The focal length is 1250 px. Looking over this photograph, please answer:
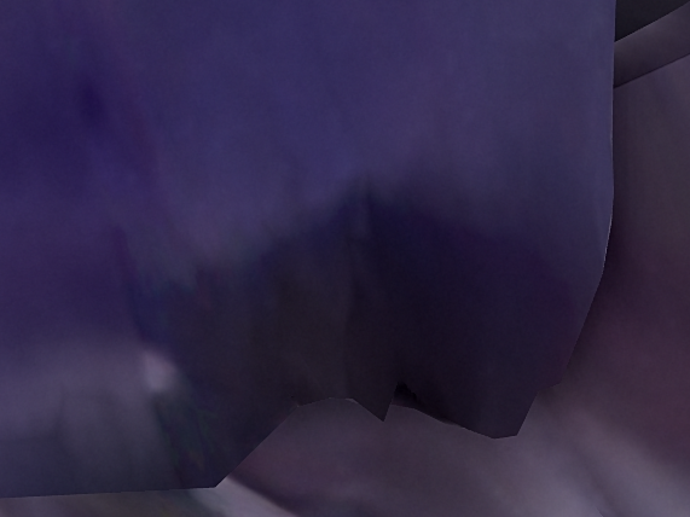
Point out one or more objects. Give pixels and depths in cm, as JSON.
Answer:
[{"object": "dark purple-blue box", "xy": [157, 7], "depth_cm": 18.6}]

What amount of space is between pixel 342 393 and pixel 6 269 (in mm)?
57

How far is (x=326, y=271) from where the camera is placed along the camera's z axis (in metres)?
0.198

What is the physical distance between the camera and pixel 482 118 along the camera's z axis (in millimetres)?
190

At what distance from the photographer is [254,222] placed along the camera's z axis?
0.194m

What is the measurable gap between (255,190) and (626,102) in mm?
64

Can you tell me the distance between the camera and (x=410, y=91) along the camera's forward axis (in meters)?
0.189

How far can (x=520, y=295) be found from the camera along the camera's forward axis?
19.4 centimetres

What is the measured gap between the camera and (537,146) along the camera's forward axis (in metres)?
0.192

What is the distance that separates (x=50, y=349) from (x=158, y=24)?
5.6cm

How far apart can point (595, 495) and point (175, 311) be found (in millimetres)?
82

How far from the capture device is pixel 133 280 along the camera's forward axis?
7.74 inches

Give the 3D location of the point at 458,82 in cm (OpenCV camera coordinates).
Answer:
(1.7, -2.6, 18.8)

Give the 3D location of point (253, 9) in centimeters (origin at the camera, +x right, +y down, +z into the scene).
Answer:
(-1.4, -3.8, 18.9)

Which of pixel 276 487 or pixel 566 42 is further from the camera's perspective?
pixel 276 487

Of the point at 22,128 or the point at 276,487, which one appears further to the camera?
the point at 276,487

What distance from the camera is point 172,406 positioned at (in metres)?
0.205

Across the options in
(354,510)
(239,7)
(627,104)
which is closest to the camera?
(239,7)
